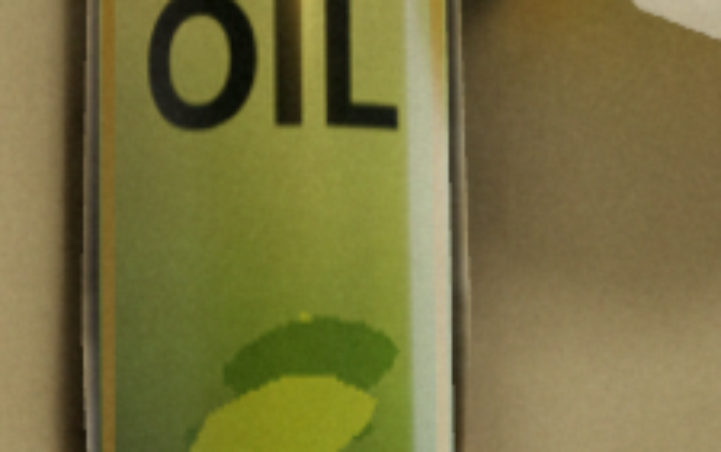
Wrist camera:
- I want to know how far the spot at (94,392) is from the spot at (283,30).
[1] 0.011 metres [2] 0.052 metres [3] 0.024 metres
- 3
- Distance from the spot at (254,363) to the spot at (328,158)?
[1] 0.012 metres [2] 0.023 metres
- 1
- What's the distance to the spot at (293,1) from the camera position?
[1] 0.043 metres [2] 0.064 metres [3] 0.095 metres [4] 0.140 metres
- 3
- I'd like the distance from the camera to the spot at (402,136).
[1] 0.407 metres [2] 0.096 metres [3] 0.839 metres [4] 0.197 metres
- 2
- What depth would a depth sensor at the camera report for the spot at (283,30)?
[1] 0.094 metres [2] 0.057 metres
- 1
